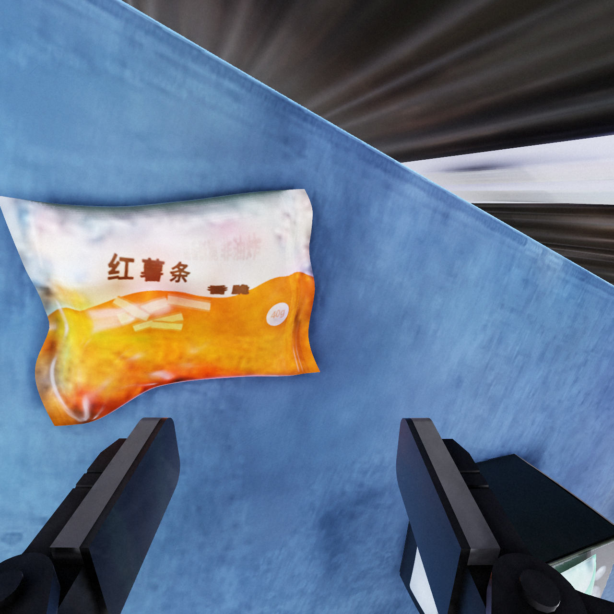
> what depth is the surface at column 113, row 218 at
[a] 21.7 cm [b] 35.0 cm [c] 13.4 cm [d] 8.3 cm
c
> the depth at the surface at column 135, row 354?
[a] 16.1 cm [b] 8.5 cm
a
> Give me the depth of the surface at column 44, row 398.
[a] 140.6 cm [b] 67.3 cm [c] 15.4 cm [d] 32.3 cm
c
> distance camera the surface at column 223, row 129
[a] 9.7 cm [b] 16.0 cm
b
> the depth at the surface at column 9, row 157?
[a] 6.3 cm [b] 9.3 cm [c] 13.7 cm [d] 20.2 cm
c
